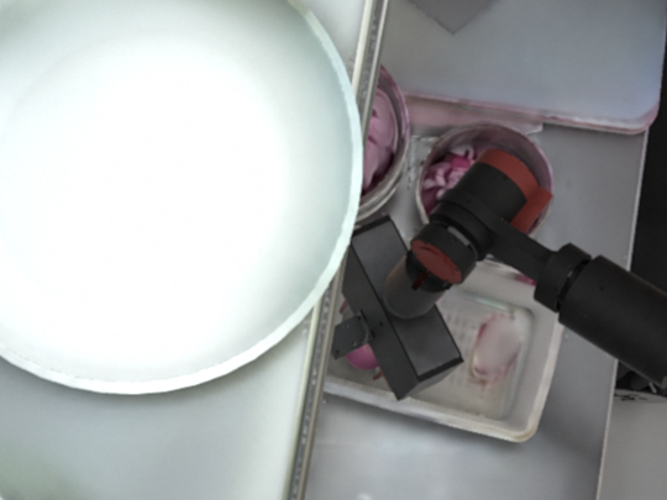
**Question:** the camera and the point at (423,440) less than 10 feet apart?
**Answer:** yes

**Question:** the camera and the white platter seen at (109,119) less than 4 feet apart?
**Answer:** yes

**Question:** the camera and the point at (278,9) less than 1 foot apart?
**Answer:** no

